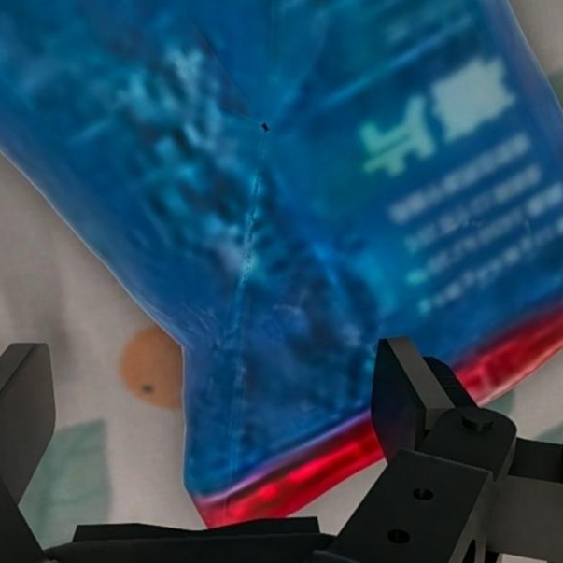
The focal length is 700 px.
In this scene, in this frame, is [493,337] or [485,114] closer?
[485,114]

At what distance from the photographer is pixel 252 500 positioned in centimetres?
16.6

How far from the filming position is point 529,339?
160 mm

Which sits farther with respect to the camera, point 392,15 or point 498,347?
point 498,347

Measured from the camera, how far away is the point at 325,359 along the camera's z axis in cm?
15.0

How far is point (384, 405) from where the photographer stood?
0.14 metres

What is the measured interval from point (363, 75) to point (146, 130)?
40 millimetres

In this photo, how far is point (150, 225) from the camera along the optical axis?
0.13m

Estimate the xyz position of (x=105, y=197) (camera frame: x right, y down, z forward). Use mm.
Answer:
(-33, -16, 129)

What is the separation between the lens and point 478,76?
13.2cm

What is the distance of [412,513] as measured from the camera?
0.08 m

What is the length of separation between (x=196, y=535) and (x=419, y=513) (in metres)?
0.03

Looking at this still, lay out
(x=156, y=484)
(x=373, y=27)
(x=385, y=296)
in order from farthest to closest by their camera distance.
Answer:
(x=156, y=484) > (x=385, y=296) > (x=373, y=27)

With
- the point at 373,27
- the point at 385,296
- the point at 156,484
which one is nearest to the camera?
the point at 373,27

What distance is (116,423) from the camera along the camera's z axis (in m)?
0.18

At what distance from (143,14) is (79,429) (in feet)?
0.34

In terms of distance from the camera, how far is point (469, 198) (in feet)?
0.46

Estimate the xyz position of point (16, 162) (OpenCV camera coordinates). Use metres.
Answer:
(-0.053, -0.024, 0.138)

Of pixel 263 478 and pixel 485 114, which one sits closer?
pixel 485 114

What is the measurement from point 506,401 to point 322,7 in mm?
110

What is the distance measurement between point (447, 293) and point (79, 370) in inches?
3.52

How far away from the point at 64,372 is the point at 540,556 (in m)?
0.11

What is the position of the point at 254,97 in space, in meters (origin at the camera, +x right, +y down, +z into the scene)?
(-0.005, -0.033, 0.126)
